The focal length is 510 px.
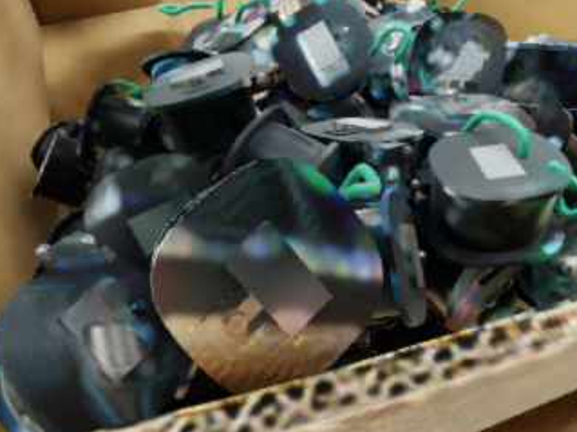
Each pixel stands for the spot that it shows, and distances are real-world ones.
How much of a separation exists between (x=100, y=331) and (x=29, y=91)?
23.4 cm

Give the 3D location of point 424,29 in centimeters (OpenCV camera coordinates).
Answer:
(4.5, -6.3, 17.9)

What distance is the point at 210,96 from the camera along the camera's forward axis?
140 mm

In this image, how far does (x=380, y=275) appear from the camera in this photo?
88mm

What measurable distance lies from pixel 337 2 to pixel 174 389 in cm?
15.4

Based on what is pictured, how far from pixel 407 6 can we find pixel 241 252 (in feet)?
0.605

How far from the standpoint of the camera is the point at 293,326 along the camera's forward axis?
0.264 ft

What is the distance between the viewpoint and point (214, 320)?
0.077 metres

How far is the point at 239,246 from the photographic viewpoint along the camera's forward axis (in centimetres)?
7.8

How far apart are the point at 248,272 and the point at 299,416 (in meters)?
0.022

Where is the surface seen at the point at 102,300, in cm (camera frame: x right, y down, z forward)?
(-3.7, 1.7, 9.8)

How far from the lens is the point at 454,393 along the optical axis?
0.272ft

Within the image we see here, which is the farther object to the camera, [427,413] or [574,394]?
[574,394]

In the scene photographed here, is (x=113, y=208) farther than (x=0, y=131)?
No

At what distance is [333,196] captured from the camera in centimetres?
8.5

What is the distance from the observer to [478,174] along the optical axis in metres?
0.131
